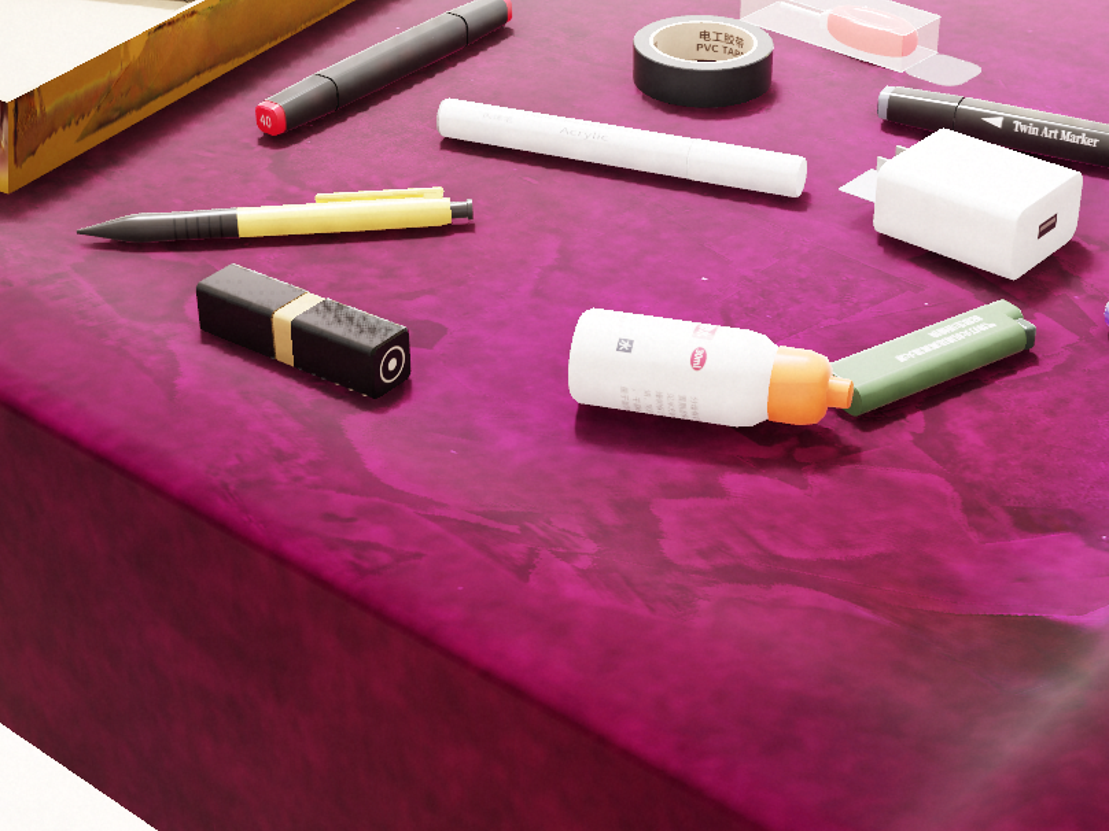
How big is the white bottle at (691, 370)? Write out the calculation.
Real size ~ 6.3 cm
Edges: (569, 353), (769, 382)
Size in the image = sqrt((769 - 569)**2 + (382 - 353)**2) = 202 px
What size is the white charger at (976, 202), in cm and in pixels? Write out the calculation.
Real size ~ 7.6 cm
Edges: (877, 169), (1073, 235)
Size in the image = sqrt((1073 - 877)**2 + (235 - 169)**2) = 207 px
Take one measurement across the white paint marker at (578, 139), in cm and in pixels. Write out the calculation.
Real size ~ 10.3 cm
Edges: (436, 116), (687, 158)
Size in the image = sqrt((687 - 436)**2 + (158 - 116)**2) = 254 px
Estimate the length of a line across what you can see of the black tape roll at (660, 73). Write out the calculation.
Real size ~ 5.7 cm
Edges: (632, 61), (772, 61)
Size in the image = 772 - 632 = 140 px
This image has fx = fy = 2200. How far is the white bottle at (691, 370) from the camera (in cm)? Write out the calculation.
Distance from the camera = focal length * real size / size in the image = 2200 * 6.3 / 202 = 68.6 cm
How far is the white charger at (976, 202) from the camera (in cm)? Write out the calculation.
Distance from the camera = focal length * real size / size in the image = 2200 * 7.6 / 207 = 80.8 cm
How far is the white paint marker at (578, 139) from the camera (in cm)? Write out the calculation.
Distance from the camera = focal length * real size / size in the image = 2200 * 10.3 / 254 = 89.2 cm
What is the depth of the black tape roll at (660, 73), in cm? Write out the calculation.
Distance from the camera = focal length * real size / size in the image = 2200 * 5.7 / 140 = 89.6 cm
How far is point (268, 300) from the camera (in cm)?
71.3
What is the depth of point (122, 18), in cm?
95.4
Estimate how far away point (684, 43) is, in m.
0.931
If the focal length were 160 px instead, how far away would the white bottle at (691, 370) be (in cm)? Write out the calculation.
Distance from the camera = focal length * real size / size in the image = 160 * 6.3 / 202 = 5.0 cm
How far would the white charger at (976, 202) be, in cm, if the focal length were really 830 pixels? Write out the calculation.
Distance from the camera = focal length * real size / size in the image = 830 * 7.6 / 207 = 30.5 cm
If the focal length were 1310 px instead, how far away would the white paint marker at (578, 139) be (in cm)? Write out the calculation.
Distance from the camera = focal length * real size / size in the image = 1310 * 10.3 / 254 = 53.1 cm
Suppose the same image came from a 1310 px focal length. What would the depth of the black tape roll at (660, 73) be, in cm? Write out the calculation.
Distance from the camera = focal length * real size / size in the image = 1310 * 5.7 / 140 = 53.3 cm
